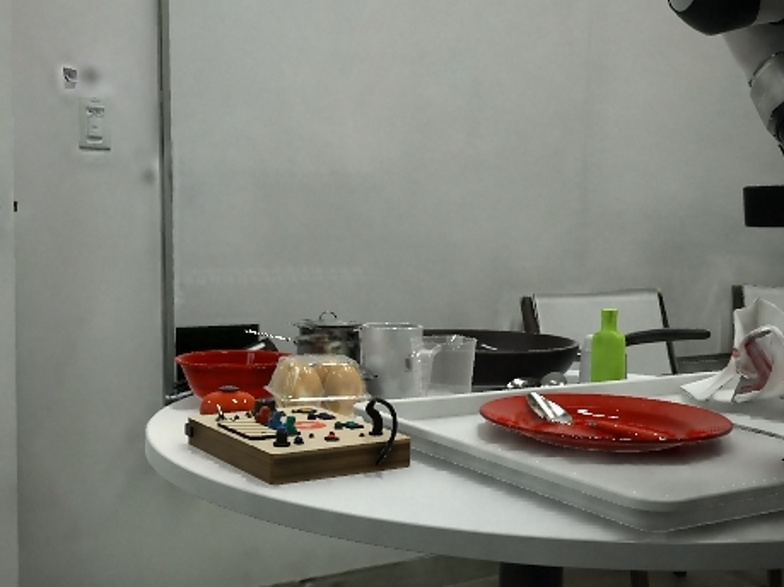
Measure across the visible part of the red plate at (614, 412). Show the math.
Real size ≈ 24.6 cm
Edge pixels: (480, 414), (732, 430)
Size in the image = sqrt((732 - 480)^2 + (430 - 414)^2) = 253 px
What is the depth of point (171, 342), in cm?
217.0
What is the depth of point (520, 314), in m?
2.656
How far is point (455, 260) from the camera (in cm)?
253.8
